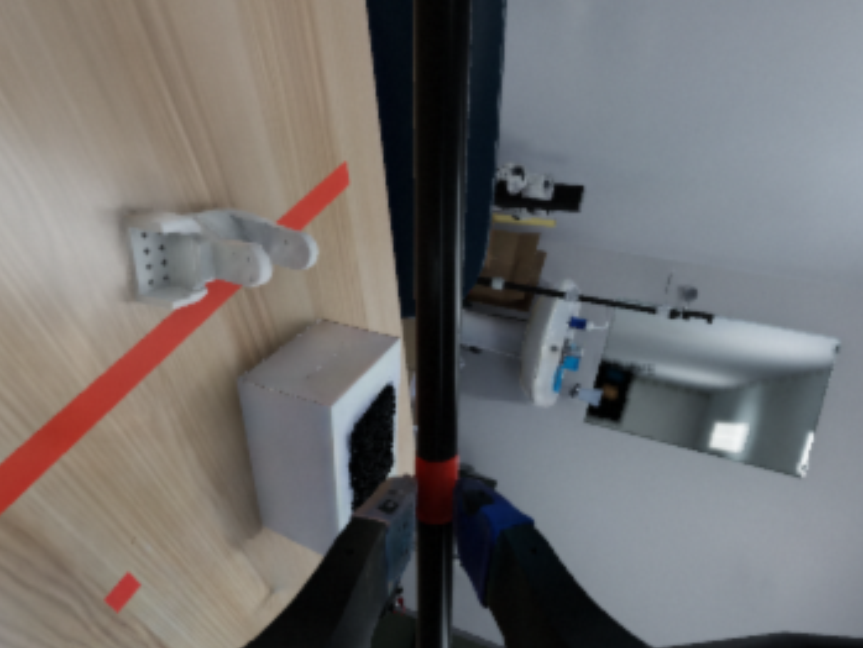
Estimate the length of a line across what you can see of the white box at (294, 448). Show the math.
True size ≈ 17.5 cm
Edges: (261, 516), (356, 326)
Apparent size = sqrt((356 - 261)^2 + (516 - 326)^2) = 212 px
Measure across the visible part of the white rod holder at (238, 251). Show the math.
True size ≈ 9.8 cm
Edges: (131, 265), (311, 235)
Apparent size = sqrt((311 - 131)^2 + (265 - 235)^2) = 182 px
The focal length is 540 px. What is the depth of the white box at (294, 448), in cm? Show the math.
Distance = focal length * true size / apparent size = 540 * 17.5 / 212 = 44.6 cm
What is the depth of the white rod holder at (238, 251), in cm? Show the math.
Distance = focal length * true size / apparent size = 540 * 9.8 / 182 = 29.1 cm
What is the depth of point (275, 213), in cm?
37.6
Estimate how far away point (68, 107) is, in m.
0.231
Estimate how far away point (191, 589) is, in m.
0.394
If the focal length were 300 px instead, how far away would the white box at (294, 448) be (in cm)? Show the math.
Distance = focal length * true size / apparent size = 300 * 17.5 / 212 = 24.8 cm
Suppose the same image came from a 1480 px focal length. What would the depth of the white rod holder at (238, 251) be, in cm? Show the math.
Distance = focal length * true size / apparent size = 1480 * 9.8 / 182 = 79.7 cm
